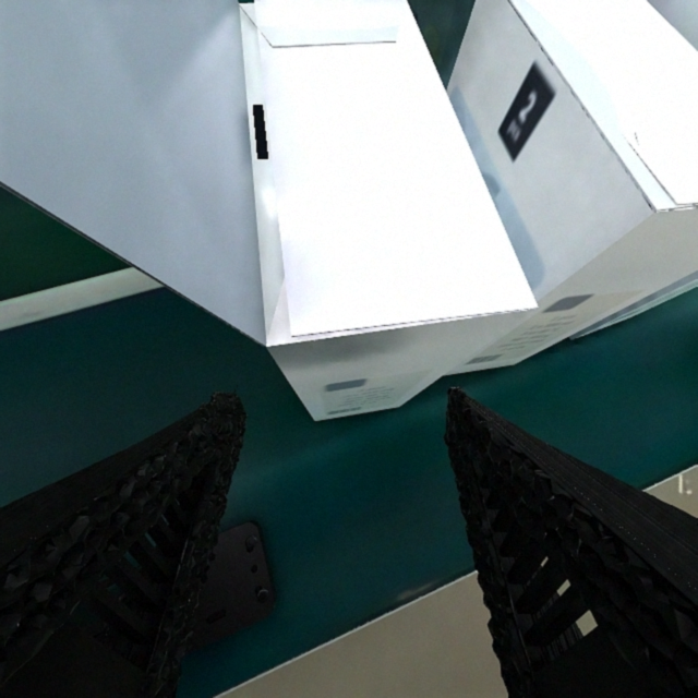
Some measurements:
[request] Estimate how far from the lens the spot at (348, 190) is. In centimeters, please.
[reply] approx. 10.6 centimeters
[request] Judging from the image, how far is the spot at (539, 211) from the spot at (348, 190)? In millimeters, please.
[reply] approx. 113 millimeters
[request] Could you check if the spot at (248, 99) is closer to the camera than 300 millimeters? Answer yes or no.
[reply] yes
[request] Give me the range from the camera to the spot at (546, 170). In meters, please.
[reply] approx. 0.146 meters
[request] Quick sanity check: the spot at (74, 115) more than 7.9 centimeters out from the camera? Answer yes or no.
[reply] no
